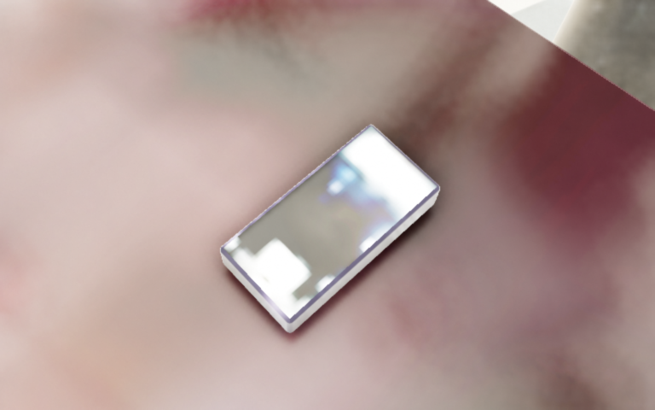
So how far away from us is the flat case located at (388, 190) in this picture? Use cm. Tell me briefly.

The camera is separated from the flat case located at (388, 190) by 37.2 cm.

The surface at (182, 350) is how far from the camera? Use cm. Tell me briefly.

The distance between the lens and the surface at (182, 350) is 35.6 cm.

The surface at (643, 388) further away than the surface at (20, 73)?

No.

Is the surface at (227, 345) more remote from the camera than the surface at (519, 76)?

No.

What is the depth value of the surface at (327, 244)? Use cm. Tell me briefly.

From the viewpoint of this photo, the surface at (327, 244) is 35.9 cm away.

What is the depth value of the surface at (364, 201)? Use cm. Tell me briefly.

The camera is separated from the surface at (364, 201) by 36.9 cm.

